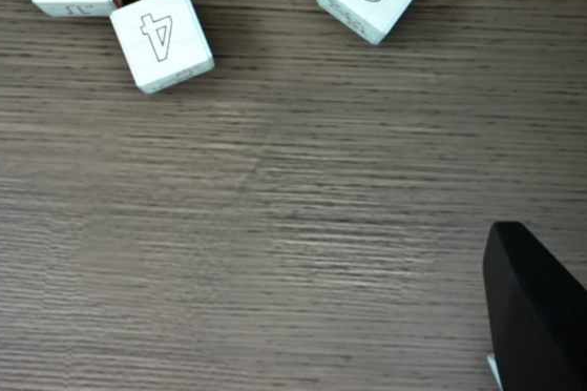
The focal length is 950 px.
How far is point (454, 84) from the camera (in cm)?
37.7
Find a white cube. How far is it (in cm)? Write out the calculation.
Position in the image: (173, 32)
Opposite edges: (125, 55), (199, 25)
Apparent size = √((199 − 125)² + (55 − 25)²) = 80 px
Physical size ≈ 2.9 cm
Depth = focal length × physical size / apparent size = 950 × 2.9 / 80 = 34.4 cm
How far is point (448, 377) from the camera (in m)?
0.37
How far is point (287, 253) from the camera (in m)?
0.38
